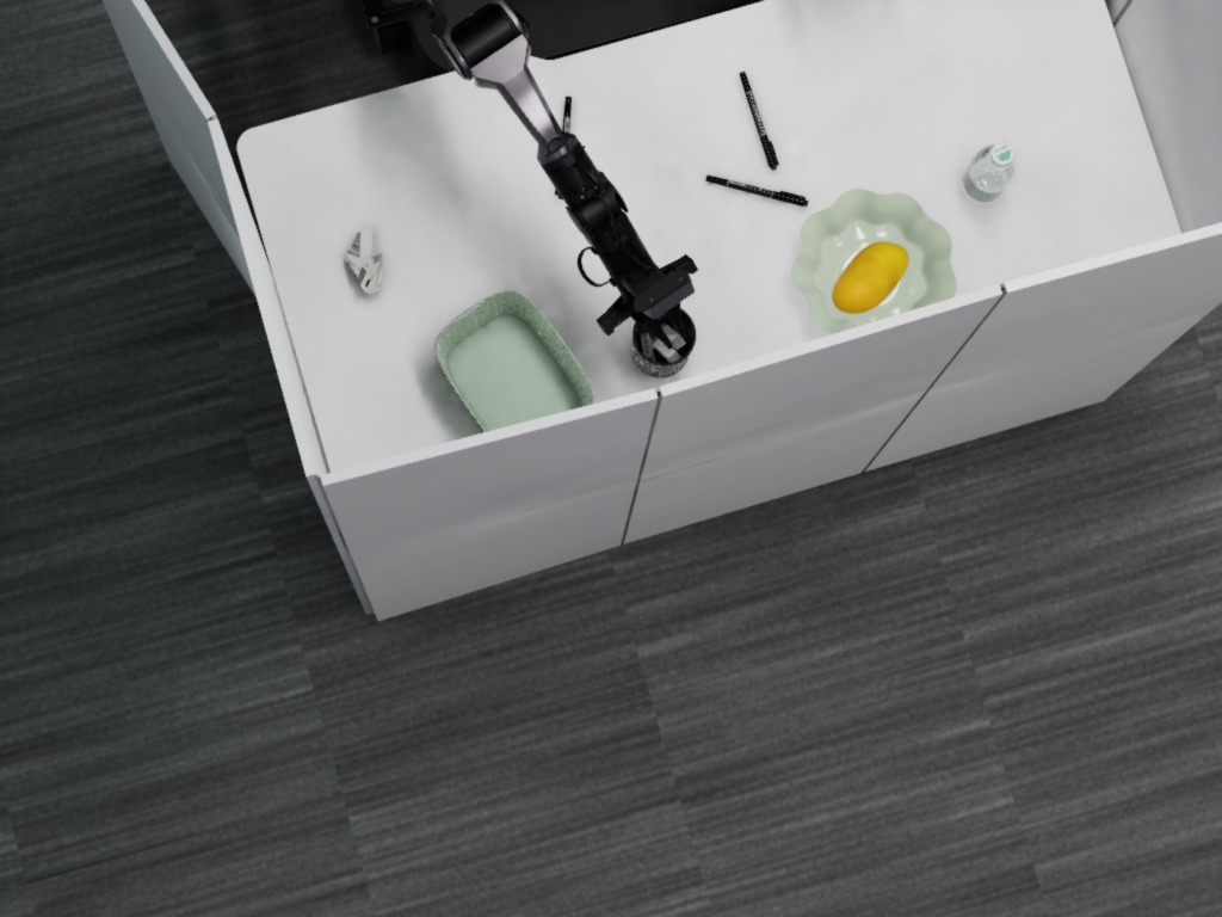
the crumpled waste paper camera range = 4.20 meters
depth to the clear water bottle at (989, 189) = 4.17 meters
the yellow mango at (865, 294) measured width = 0.07 meters
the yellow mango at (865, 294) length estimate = 0.12 meters
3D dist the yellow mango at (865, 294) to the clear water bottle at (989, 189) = 0.21 meters
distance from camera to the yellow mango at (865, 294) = 4.18 meters
